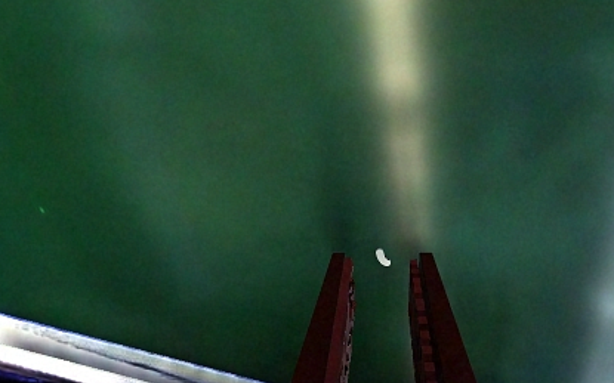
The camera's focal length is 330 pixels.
The depth of point (176, 150) is 0.12 m.
The Euclidean distance from point (176, 150) to point (363, 190) measures 0.06 m.
In this image, point (145, 289) is behind point (422, 89) by roughly 0.05 m.
The estimated depth of point (299, 197) from the camera is 0.12 m.
The photo places point (301, 119) at a depth of 0.11 m.
The camera sees point (315, 68) at a depth of 0.10 m.
From the viewpoint of this photo, point (363, 190) is 0.11 m away.
